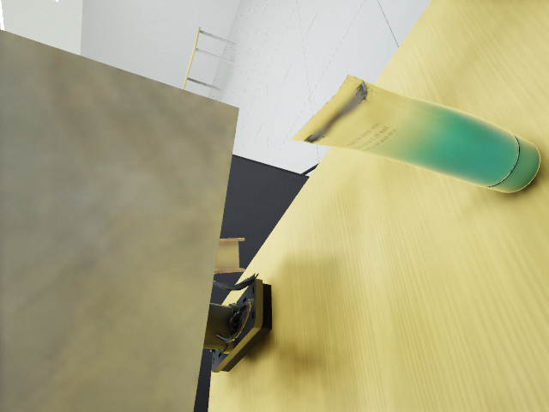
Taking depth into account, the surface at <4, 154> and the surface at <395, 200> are 28 cm apart.
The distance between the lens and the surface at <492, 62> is 26 cm.
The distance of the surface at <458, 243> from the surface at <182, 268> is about 18 cm.
